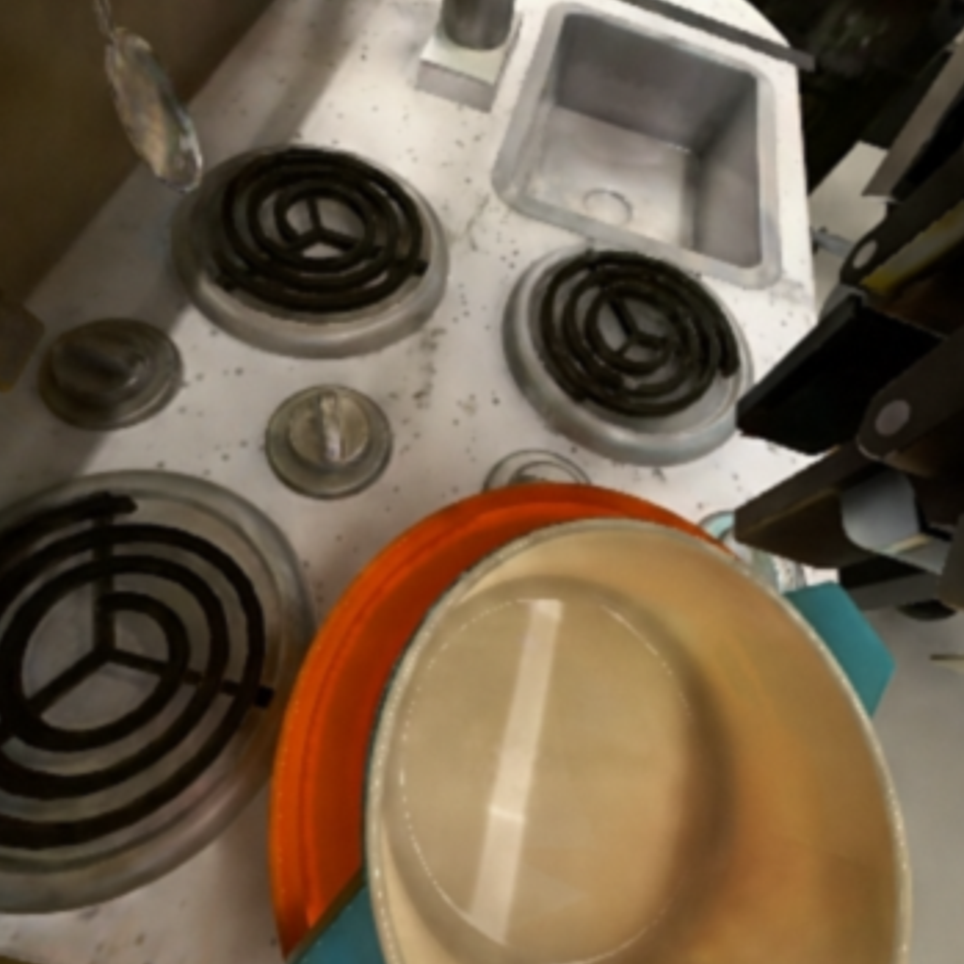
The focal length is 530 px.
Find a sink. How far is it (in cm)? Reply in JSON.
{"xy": [686, 178], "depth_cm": 45.5}
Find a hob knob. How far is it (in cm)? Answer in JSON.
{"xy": [81, 371], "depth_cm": 20.9}
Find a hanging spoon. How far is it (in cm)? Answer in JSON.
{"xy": [136, 98], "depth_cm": 17.4}
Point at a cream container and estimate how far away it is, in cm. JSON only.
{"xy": [656, 796], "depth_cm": 16.9}
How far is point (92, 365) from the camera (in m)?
0.210
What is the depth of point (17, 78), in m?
0.198
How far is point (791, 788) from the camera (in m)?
0.148
